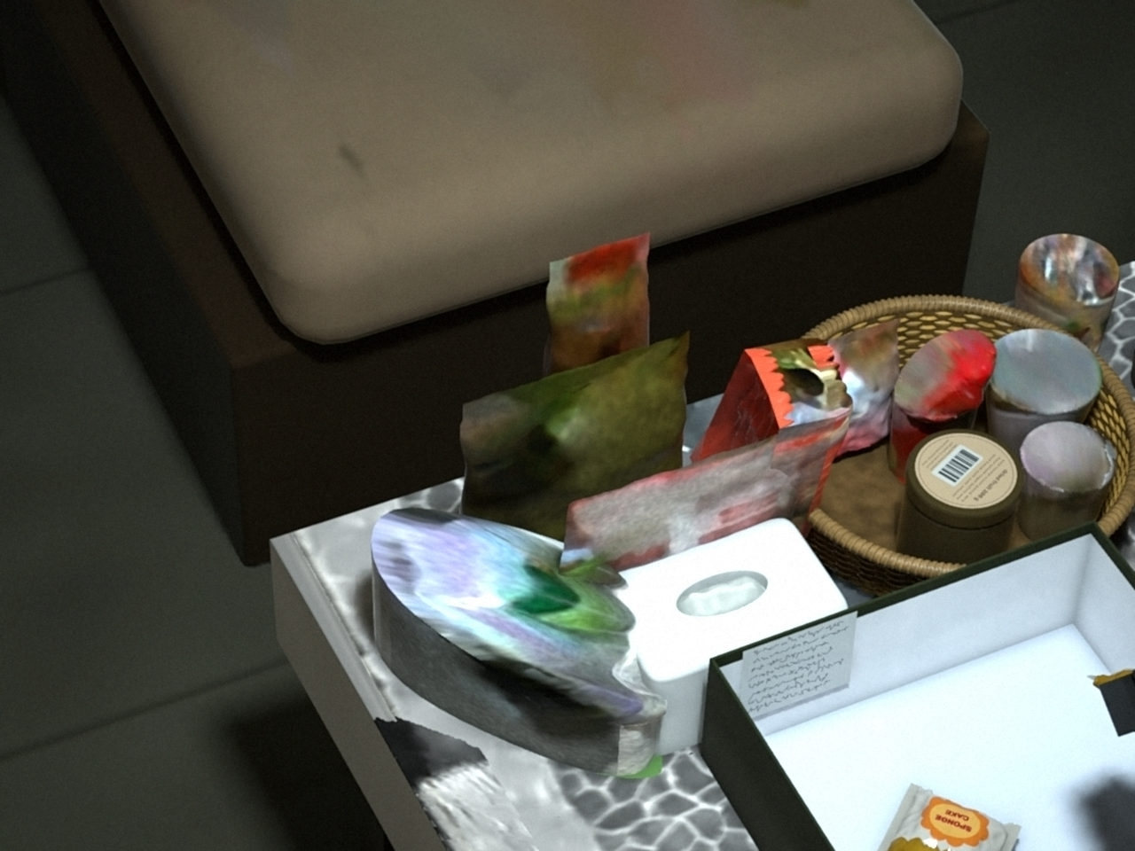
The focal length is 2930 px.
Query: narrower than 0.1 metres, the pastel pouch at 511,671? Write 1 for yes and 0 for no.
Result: 0
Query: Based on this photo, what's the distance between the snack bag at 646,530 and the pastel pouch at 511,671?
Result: 0.15 metres
